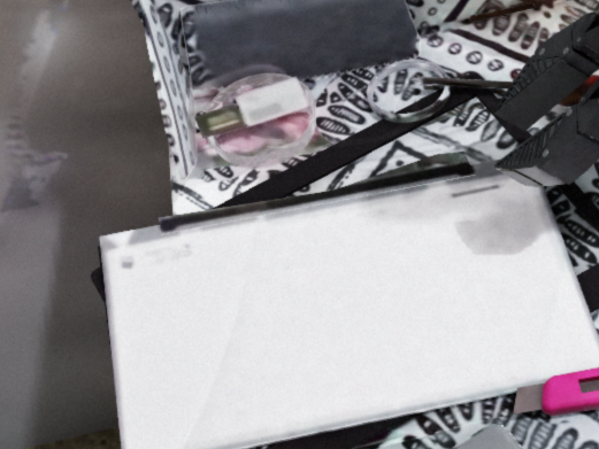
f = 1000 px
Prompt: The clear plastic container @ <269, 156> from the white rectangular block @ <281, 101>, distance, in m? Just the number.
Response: 0.053

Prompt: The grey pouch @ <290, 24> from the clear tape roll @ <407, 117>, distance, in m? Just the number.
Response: 0.117

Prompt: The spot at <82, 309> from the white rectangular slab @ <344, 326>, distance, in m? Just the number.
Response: 0.627

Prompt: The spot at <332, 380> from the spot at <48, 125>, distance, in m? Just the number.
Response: 0.464

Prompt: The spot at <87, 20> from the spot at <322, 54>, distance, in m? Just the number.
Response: 0.220

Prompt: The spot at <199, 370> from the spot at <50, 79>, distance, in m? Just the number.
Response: 0.382

